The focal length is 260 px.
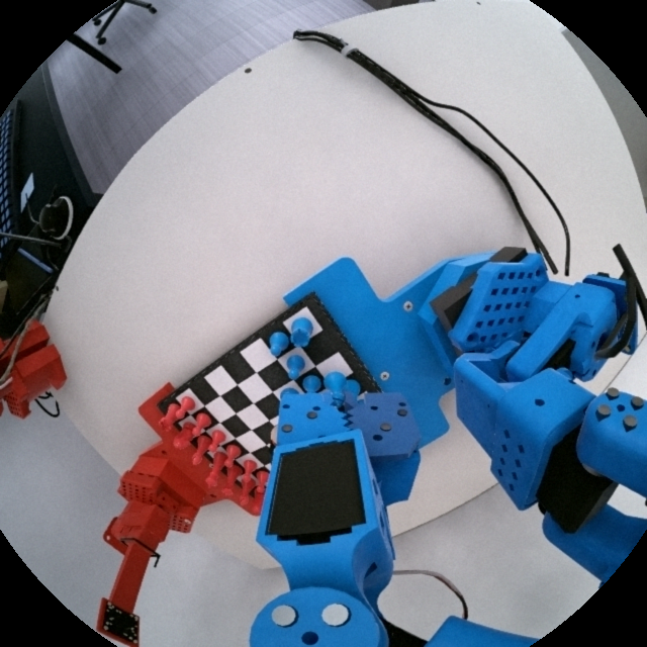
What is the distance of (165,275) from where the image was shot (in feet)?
0.659

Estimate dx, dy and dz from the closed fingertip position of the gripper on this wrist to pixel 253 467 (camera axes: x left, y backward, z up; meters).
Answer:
(0.068, -0.056, -0.094)

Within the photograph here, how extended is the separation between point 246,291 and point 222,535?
402 millimetres

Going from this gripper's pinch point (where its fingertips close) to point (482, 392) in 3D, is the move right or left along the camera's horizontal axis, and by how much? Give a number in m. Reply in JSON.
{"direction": "right", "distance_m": 0.071}

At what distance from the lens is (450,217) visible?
191 millimetres

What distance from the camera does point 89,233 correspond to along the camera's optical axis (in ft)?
0.606

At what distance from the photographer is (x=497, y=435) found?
8.5 centimetres

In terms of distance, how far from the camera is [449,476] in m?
0.275

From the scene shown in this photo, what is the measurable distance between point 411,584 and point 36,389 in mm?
566

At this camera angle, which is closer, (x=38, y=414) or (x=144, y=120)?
(x=38, y=414)

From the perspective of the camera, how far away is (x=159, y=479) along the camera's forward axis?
219 millimetres

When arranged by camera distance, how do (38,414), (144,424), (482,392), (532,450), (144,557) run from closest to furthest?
(532,450), (482,392), (144,557), (144,424), (38,414)

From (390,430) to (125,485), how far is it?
1.034 feet

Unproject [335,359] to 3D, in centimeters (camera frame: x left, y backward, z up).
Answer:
(-0.9, -20.5, -2.8)

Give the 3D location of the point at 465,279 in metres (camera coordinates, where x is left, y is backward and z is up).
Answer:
(-0.098, -0.162, 0.030)

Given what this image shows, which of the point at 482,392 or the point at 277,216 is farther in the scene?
the point at 277,216

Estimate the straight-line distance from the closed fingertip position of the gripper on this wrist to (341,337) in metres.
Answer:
0.051

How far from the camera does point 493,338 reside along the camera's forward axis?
143 millimetres

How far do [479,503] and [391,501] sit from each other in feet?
1.104

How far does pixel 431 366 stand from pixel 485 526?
11.33 inches

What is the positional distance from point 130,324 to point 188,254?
0.321ft

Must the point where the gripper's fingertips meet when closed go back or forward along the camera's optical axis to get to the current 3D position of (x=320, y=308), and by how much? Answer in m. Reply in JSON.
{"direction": "forward", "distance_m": 0.022}

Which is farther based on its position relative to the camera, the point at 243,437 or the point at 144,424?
the point at 144,424

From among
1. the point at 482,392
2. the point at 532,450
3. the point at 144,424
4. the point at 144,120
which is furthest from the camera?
the point at 144,120

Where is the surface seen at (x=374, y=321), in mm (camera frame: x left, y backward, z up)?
(-39, -202, 1)

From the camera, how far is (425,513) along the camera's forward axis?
29.8 centimetres

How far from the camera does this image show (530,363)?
106 millimetres
